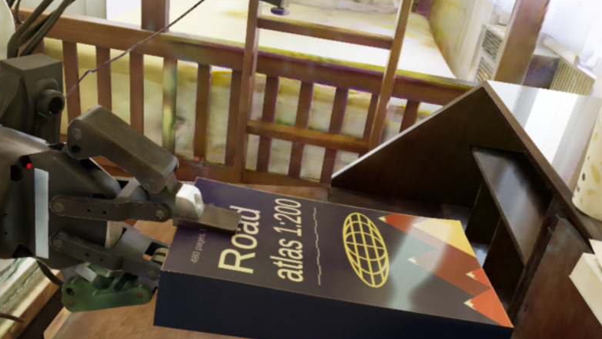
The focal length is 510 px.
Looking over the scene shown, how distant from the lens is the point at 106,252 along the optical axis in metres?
0.30

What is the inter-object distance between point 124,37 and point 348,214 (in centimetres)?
128.8

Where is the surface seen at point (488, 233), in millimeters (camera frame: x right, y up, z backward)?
(323, -110, -881)

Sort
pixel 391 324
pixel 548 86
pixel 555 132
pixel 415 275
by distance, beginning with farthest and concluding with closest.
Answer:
pixel 548 86, pixel 555 132, pixel 415 275, pixel 391 324

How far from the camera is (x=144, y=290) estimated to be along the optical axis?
31.5 centimetres

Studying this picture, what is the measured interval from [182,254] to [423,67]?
1.77m

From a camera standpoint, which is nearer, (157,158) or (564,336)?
(157,158)

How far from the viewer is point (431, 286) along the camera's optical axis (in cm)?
29.4

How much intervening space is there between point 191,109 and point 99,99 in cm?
27.7

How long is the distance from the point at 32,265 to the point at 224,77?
2.936 ft

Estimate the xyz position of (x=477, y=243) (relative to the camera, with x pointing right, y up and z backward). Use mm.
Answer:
(308, -130, -891)

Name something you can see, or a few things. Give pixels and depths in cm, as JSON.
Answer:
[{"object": "thick navy book", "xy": [288, 280], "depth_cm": 27.1}]

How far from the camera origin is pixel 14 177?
0.945 ft

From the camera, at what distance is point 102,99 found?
1.54 meters

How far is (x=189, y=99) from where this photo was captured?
61.04 inches

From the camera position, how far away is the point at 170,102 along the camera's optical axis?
1.52 meters

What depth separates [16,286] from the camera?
0.71 metres

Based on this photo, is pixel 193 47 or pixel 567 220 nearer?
pixel 567 220
